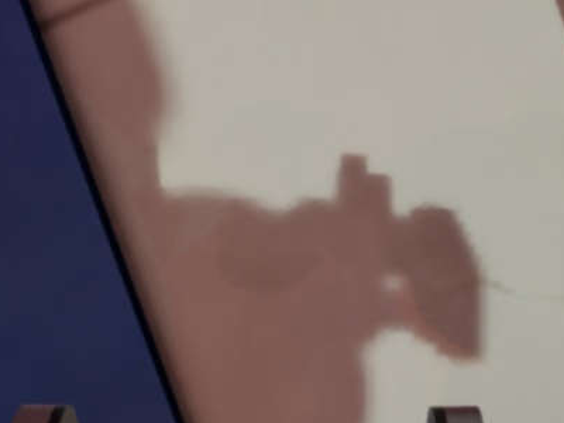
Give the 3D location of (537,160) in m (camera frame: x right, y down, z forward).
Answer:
(0.069, -0.014, 0.228)

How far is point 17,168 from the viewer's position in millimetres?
273

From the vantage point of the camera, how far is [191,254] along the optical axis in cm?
26.5

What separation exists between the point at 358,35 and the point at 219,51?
0.042 m

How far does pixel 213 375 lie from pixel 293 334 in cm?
3.1

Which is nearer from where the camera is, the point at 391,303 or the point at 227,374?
the point at 391,303

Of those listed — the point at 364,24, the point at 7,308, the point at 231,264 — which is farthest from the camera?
the point at 7,308

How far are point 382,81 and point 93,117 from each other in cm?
9.2

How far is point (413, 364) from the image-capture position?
249mm

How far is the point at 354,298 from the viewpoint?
25.1 cm

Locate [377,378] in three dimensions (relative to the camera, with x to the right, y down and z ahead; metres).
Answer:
(0.028, 0.050, 0.253)

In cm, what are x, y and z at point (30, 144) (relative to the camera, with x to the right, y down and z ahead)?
(-7.8, -2.1, 27.0)

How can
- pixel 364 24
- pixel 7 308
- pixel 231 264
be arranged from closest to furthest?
pixel 364 24 → pixel 231 264 → pixel 7 308

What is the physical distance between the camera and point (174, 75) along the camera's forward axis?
0.257 metres

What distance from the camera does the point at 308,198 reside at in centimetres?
25.1

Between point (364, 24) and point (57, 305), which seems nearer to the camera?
point (364, 24)

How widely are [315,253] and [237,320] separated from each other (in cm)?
3.4

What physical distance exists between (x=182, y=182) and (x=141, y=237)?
0.90 inches

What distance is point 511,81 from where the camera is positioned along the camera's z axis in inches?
8.95

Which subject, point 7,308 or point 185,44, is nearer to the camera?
point 185,44

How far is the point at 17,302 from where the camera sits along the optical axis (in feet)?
0.924

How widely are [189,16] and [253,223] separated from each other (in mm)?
64

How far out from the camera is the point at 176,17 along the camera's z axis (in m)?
0.254
